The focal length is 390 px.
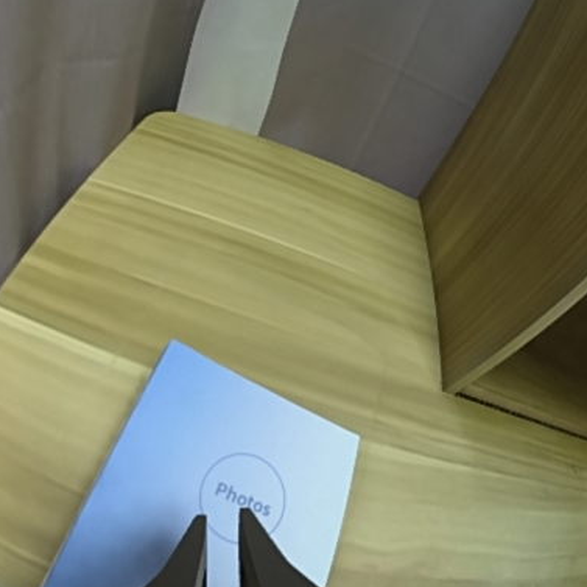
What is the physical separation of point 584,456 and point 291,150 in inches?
18.14

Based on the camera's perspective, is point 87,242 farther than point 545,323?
Yes

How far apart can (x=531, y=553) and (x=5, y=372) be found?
0.396m

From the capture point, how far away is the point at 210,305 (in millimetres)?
259

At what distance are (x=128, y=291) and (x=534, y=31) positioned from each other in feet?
1.370

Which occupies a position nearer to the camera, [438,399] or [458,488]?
[458,488]

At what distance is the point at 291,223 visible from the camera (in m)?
0.342

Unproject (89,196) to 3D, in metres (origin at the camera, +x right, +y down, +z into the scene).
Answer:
(-0.163, -0.081, 0.281)

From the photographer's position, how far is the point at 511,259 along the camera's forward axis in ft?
0.844

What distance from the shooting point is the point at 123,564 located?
0.119 metres

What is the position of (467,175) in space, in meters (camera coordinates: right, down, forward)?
(0.175, -0.114, 0.351)

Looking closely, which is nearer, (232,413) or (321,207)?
(232,413)

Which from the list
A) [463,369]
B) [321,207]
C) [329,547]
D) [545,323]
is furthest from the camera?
[321,207]

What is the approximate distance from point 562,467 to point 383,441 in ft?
0.705

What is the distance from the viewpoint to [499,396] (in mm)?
283

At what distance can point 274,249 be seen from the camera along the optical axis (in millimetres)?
313

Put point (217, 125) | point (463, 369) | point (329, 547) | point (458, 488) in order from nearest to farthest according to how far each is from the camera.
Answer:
point (329, 547) < point (458, 488) < point (463, 369) < point (217, 125)

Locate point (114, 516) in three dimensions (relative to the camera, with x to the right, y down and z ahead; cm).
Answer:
(-6.9, 9.1, 12.8)

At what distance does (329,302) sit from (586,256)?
0.186 meters

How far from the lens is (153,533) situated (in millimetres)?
133

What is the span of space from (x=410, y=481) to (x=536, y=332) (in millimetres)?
125

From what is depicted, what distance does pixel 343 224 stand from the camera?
367 millimetres

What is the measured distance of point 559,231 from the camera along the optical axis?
21.4cm
